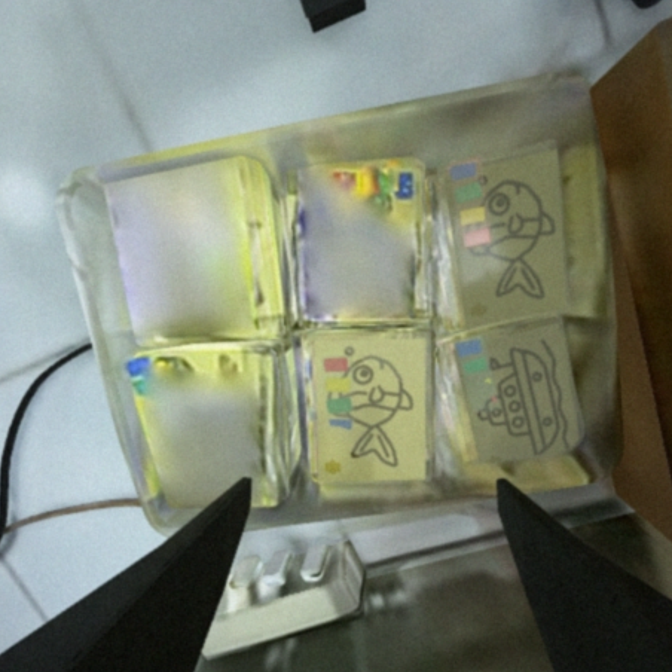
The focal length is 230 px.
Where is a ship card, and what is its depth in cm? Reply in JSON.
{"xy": [531, 376], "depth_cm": 18.4}
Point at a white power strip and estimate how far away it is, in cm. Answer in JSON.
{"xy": [338, 570], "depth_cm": 23.1}
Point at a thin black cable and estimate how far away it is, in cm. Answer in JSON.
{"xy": [9, 448], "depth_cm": 25.0}
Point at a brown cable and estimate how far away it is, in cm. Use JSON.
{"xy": [137, 504], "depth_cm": 25.3}
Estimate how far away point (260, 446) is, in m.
0.18
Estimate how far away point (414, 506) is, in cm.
17.3
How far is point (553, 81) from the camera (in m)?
0.14
